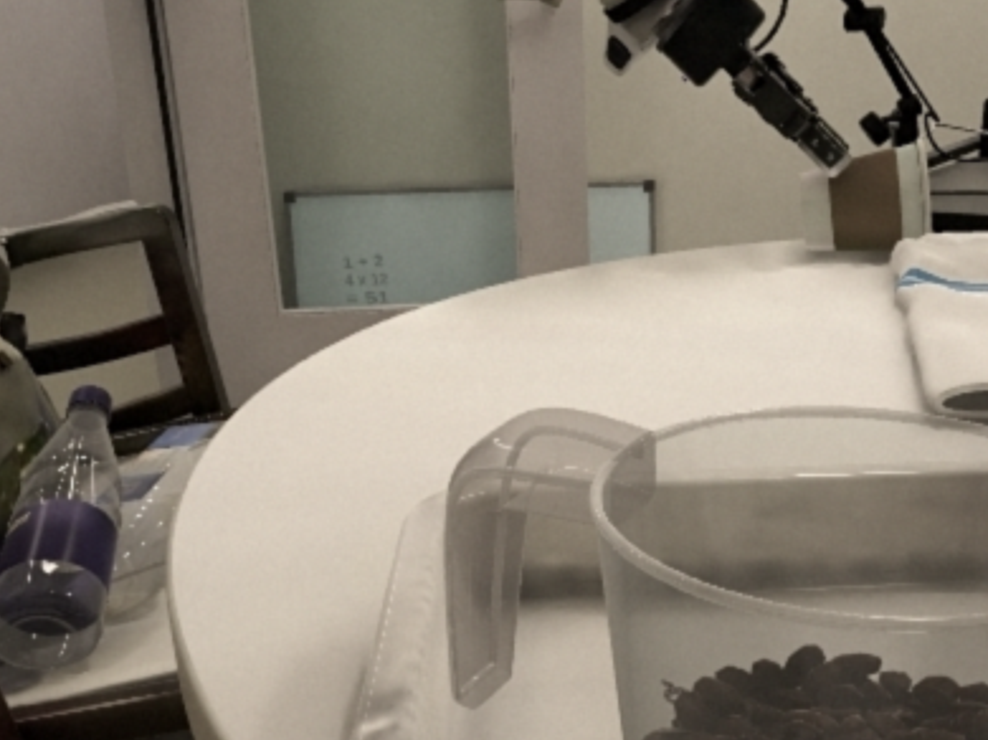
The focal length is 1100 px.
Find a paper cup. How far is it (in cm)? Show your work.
Position in the image: (890, 206)
Edge pixels: (800, 205), (929, 192)
Span in the image = √((929 - 800)² + (205 - 192)²) = 130 px
Physical span ≈ 9.3 cm
Depth = focal length · physical span / span in the image = 1100 · 9.3 / 130 = 78.7 cm
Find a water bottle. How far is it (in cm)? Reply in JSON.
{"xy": [39, 568], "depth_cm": 61.9}
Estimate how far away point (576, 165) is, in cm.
249.5
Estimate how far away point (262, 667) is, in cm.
30.1
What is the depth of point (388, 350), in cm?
62.0
